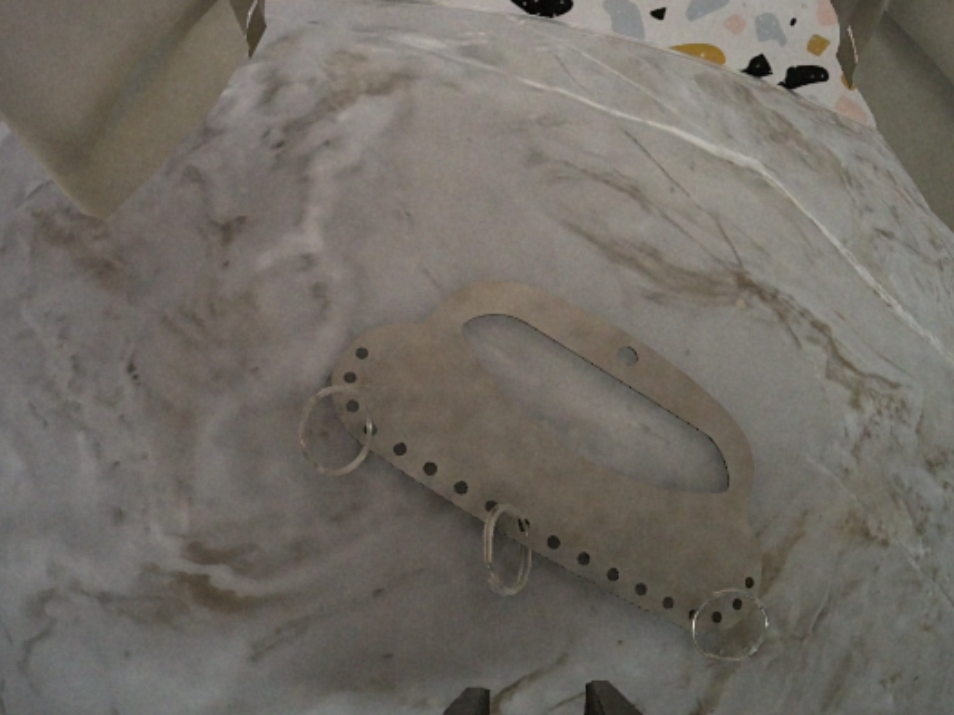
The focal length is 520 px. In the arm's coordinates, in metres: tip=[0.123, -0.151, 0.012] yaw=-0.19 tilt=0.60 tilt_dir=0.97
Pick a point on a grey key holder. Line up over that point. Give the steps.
Grey key holder: pixel (430, 374)
Where the gripper would land: (486, 678)
Offset right in the image ≈ -0.020 m
Offset up in the image ≈ 0.086 m
Image right, in the arm's axes = (cos(yaw), sin(yaw)) = (cos(-0.19), sin(-0.19)) = (0.982, -0.189)
Image up, in the arm's axes = (-sin(yaw), cos(yaw)) = (0.189, 0.982)
Move = offset right * image right + offset up * image up = -0.020 * (0.982, -0.189) + 0.086 * (0.189, 0.982) = (-0.003, 0.088) m
Target = tip + move = (0.123, -0.151) + (-0.003, 0.088) = (0.120, -0.063) m
Distance to move = sqrt((-0.003)^2 + 0.088^2) = 0.088 m
Lined up to begin with (within 0.02 m)? 0.088 >= 0.02, so no
